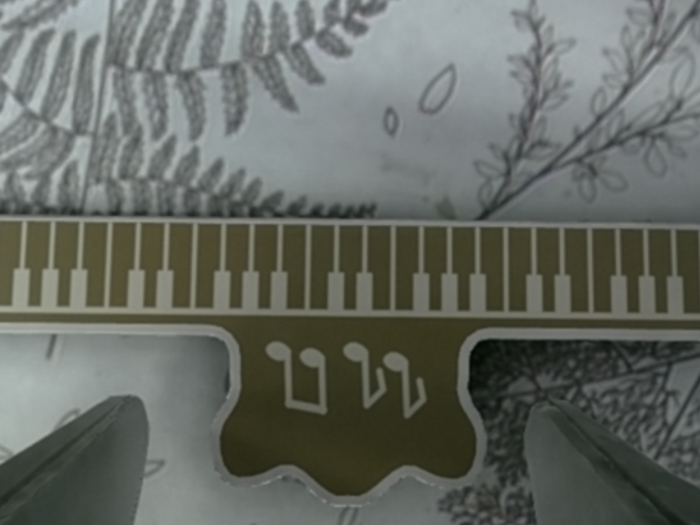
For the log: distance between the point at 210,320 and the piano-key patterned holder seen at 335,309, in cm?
Roughly 2.0 centimeters.
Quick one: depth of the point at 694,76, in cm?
Maybe 14.3 centimeters.
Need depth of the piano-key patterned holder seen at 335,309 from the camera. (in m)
Somewhere near 0.143 meters.
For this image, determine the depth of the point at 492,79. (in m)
Around 0.143 meters.
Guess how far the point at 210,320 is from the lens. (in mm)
Close to 143 millimeters.
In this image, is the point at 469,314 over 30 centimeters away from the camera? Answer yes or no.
no
